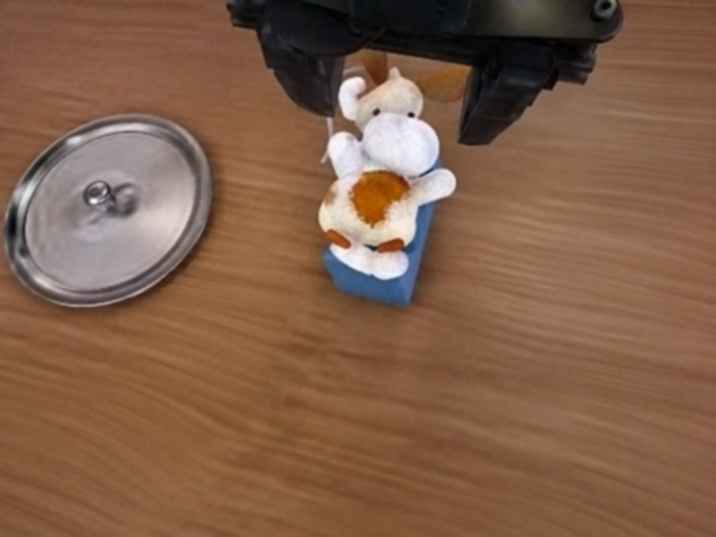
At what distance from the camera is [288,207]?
1.093 ft

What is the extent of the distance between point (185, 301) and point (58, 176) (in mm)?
94

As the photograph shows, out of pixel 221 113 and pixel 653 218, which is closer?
pixel 653 218

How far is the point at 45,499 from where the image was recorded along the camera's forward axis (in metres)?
0.296

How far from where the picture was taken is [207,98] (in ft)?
1.208

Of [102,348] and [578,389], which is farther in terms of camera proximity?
[102,348]

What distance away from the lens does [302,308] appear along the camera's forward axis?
1.021ft

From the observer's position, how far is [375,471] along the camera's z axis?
278 millimetres

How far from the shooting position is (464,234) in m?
0.313

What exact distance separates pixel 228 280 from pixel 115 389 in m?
0.062

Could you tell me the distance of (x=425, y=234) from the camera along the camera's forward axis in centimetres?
31.2

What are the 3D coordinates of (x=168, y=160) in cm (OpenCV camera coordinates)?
(-8.6, -4.9, 35.1)

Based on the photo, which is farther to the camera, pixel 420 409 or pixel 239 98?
pixel 239 98

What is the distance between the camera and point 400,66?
356 millimetres

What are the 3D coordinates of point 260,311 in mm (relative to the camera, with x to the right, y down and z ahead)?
(-39, 17, 314)

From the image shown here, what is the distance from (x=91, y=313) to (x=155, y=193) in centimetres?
5.9

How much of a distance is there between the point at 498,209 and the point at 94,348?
0.575 feet
